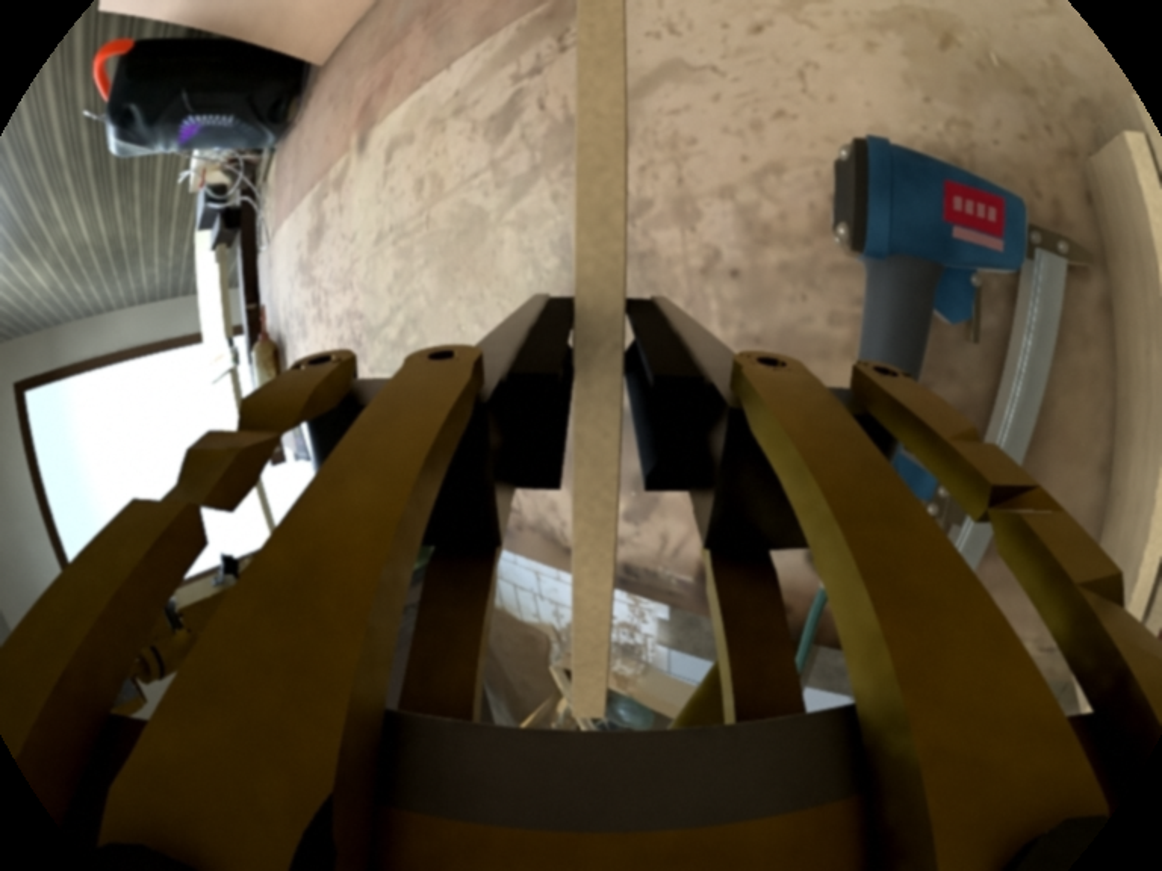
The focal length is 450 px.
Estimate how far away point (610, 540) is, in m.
0.135
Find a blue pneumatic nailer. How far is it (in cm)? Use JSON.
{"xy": [925, 200], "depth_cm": 13.1}
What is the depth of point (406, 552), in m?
0.025
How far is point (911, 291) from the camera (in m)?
0.153
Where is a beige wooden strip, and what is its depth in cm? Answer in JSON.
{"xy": [599, 257], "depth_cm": 11.1}
